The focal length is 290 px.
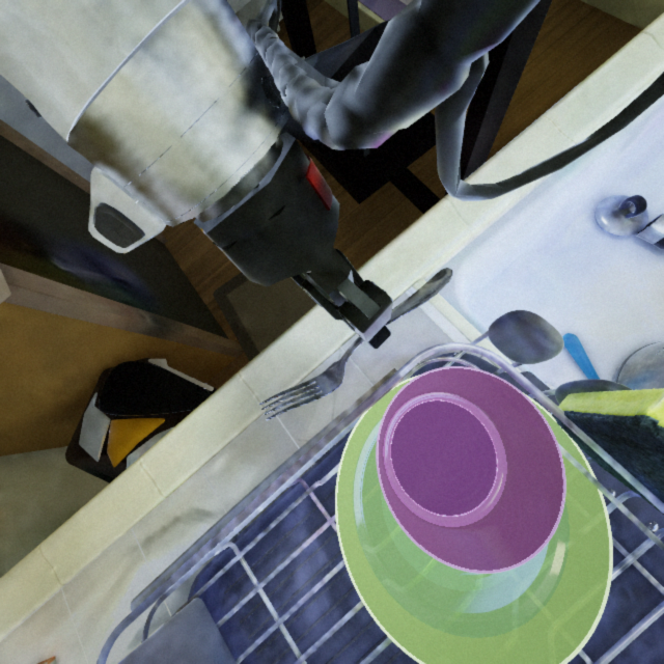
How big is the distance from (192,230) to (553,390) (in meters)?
1.75

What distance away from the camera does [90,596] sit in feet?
1.11

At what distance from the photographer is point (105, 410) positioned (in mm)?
813

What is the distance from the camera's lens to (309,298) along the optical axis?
1360 millimetres

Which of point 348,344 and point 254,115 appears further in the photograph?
point 348,344

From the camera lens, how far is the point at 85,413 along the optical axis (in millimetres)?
838

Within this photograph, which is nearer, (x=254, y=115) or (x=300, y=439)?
(x=254, y=115)

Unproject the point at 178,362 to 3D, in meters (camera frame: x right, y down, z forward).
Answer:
(-0.570, 0.114, 1.099)

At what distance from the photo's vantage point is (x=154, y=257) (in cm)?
131.9

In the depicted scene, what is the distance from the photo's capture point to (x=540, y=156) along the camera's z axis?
0.35 metres

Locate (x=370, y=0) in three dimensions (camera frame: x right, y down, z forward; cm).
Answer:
(5.9, -49.9, 44.4)

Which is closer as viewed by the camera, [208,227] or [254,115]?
[254,115]

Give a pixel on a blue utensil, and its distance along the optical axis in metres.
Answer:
(584,363), 0.440 metres

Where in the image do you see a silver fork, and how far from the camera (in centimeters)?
[333,375], 27.8 centimeters

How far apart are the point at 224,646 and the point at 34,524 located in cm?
100.2

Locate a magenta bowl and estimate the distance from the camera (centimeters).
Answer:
[429, 420], 24.2 centimeters

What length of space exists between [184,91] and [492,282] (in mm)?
499

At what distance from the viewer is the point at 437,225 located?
34.6 centimetres

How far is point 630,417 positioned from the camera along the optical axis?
139 millimetres

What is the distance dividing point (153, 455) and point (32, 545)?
86.9 centimetres
